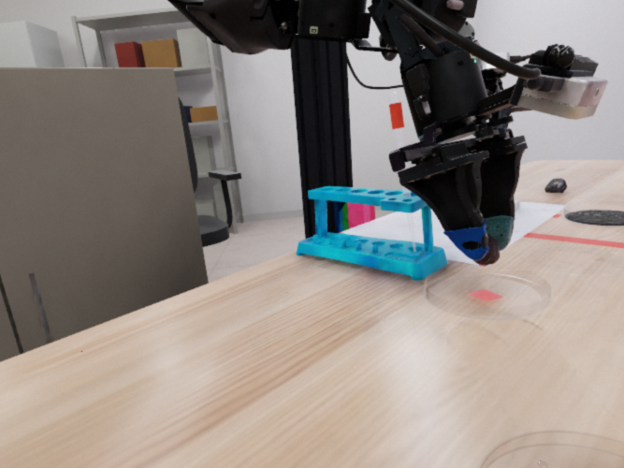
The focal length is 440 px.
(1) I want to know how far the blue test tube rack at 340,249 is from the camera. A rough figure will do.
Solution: around 48 centimeters
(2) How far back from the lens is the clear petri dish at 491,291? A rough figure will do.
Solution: around 37 centimeters
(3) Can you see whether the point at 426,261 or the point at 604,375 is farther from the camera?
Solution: the point at 426,261
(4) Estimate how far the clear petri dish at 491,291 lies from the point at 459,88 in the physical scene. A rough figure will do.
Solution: around 17 centimeters
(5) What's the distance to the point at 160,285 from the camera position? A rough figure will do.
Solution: around 108 centimeters
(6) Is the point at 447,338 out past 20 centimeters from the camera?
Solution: yes
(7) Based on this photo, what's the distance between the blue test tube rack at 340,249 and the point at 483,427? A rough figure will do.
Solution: around 27 centimeters
